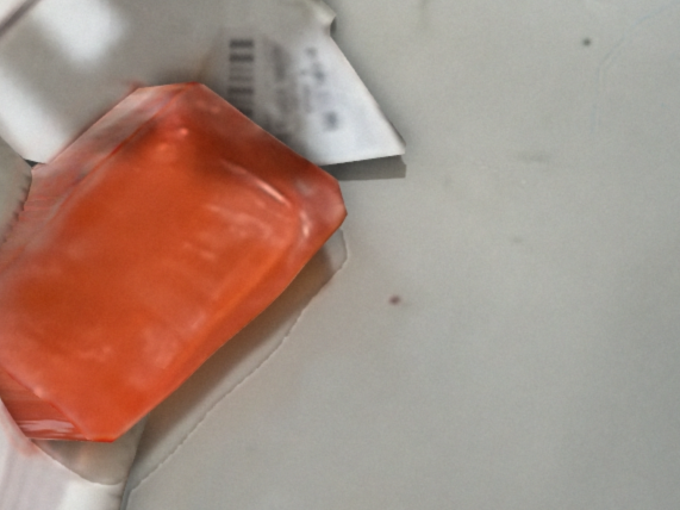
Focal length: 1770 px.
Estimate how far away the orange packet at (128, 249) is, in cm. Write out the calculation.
Real size ≈ 12.8 cm
Endpoints: (50, 163), (218, 349)
Apparent size = √((218 − 50)² + (349 − 163)²) = 251 px
Depth = focal length × real size ÷ apparent size = 1770 × 12.8 ÷ 251 = 90.3 cm
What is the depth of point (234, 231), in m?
0.847
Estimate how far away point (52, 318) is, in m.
0.842
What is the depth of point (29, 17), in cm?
91.6
